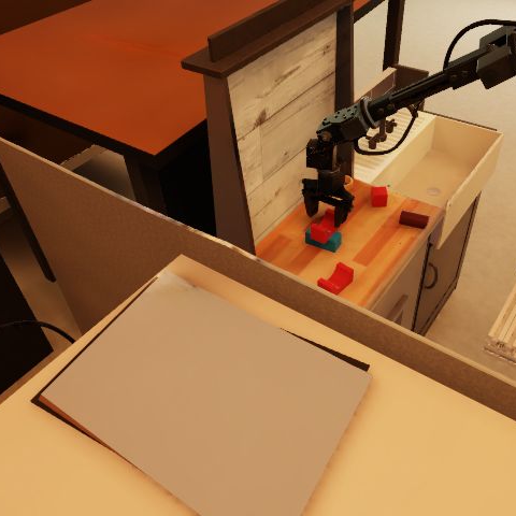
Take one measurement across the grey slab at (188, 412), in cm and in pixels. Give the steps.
Actual size ≈ 21.3 cm
Endpoints: (154, 480), (242, 309)
Size in the image = √((242 − 154)² + (480 − 309)²) = 192 px
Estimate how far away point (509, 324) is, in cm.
74.8
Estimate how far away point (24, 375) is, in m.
1.454
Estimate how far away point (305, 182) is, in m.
0.917
